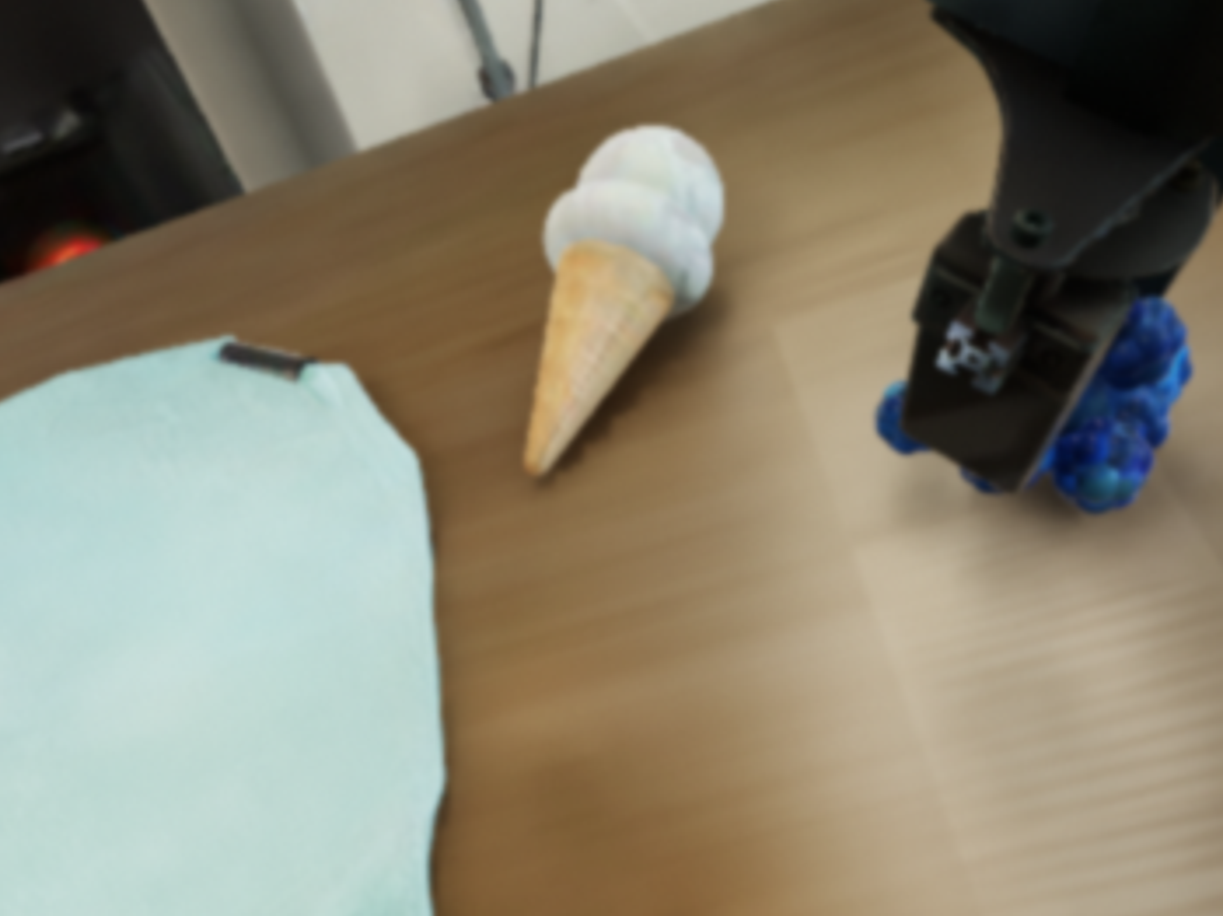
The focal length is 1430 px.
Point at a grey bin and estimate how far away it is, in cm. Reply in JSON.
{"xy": [232, 71], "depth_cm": 148.7}
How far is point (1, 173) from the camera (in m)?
1.733
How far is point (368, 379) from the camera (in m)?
0.400
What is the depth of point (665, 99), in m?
0.462
